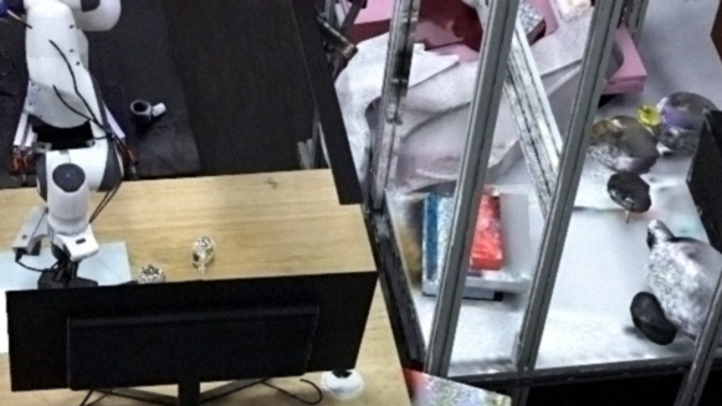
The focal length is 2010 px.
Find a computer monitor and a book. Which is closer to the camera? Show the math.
Computer monitor: at (337, 309), depth ~ 411.7 cm
Book: at (429, 201), depth ~ 483.9 cm
Compare the depths: 411.7 < 483.9
Answer: computer monitor
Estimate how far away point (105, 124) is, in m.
4.29
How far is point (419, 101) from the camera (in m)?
4.92
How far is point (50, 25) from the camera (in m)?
4.18
